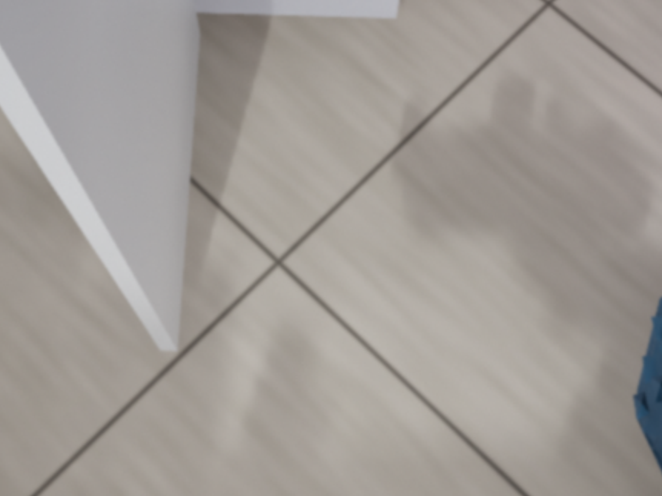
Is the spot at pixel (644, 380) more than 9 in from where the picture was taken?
No

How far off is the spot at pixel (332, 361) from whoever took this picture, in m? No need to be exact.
Around 1.01 m.

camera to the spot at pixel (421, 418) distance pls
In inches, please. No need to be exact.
It's roughly 39 in from the lens.

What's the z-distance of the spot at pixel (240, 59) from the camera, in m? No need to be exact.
It's 1.12 m away.

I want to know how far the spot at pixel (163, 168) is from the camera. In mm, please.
It's roughly 885 mm from the lens.

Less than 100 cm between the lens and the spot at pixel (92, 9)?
Yes

